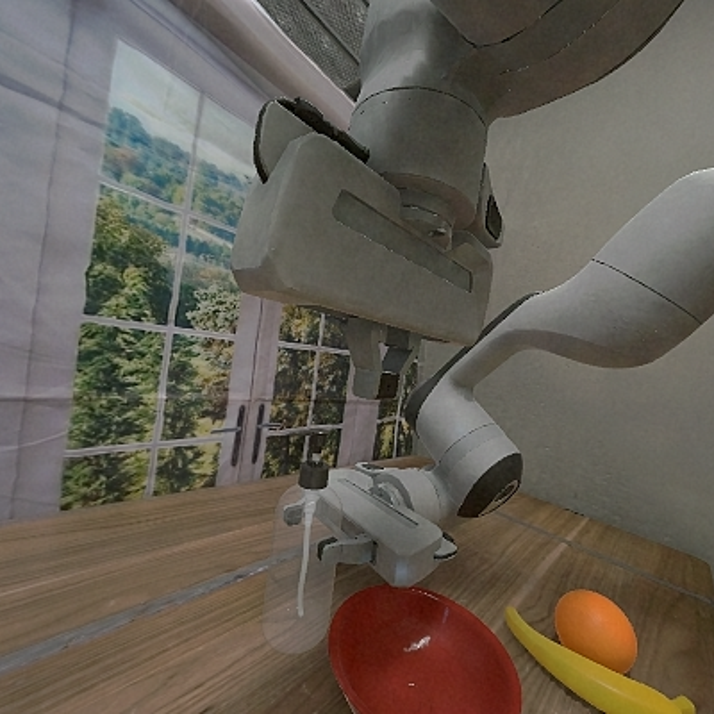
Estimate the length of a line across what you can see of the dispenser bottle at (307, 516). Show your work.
Physical span ≈ 21.0 cm
Opposite edges: (290, 654), (319, 428)
Span in pixels = √((319 - 290)² + (654 - 428)²) = 228 px
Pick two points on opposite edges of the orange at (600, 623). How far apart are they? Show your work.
Physical span ≈ 6.5 cm
Opposite edges: (584, 656), (611, 601)
Span in pixels = √((611 - 584)² + (656 - 601)²) = 61 px
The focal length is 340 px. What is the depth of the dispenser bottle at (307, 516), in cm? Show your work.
Distance from the camera = focal length × physical span / span in pixels = 340 × 21.0 / 228 = 31.3 cm
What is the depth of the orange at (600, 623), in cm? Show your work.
Distance from the camera = focal length × physical span / span in pixels = 340 × 6.5 / 61 = 36.2 cm
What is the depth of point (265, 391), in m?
0.73
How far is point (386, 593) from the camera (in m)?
0.37
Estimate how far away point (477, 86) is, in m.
0.18
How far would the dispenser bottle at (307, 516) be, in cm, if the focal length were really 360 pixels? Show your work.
Distance from the camera = focal length × physical span / span in pixels = 360 × 21.0 / 228 = 33.2 cm
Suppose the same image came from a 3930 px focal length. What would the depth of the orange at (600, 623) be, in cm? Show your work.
Distance from the camera = focal length × physical span / span in pixels = 3930 × 6.5 / 61 = 418.8 cm
